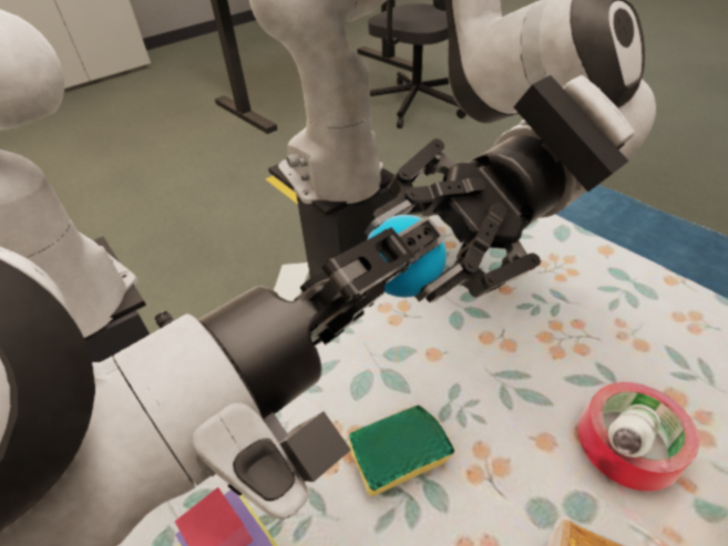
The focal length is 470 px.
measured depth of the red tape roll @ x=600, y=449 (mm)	474
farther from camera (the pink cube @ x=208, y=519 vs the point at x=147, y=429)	pink cube @ x=208, y=519
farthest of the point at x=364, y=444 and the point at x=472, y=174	point at x=364, y=444
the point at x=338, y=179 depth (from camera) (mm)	830
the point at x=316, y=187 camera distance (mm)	843
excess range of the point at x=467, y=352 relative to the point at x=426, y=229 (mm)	279
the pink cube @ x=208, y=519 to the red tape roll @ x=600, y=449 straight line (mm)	377
